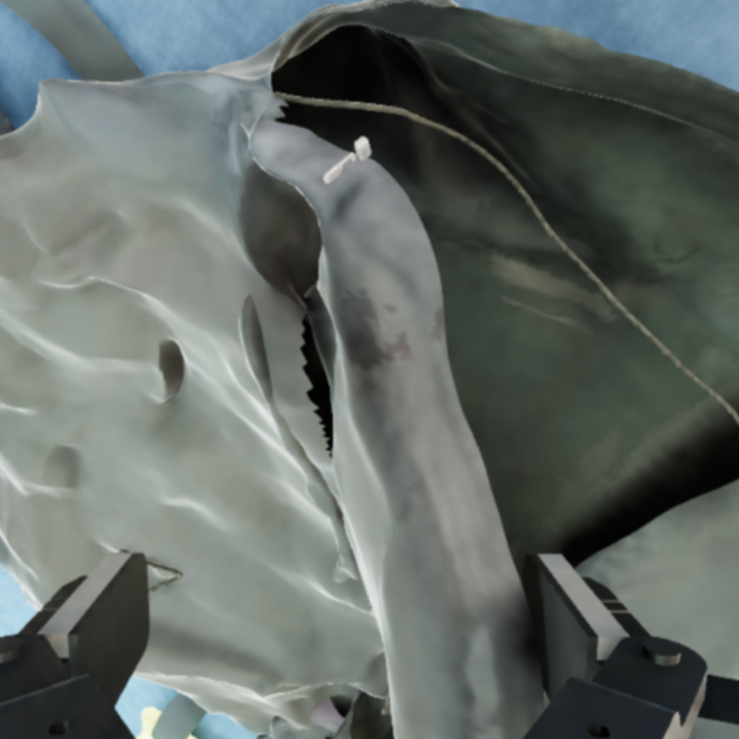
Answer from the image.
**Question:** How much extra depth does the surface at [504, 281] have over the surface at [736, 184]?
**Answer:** 4.6 cm

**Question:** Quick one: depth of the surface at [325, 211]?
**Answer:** 13.4 cm

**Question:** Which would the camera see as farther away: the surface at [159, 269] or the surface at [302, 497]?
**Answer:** the surface at [302, 497]

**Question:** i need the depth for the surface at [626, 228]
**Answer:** 19.5 cm

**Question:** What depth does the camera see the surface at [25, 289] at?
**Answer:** 21.2 cm

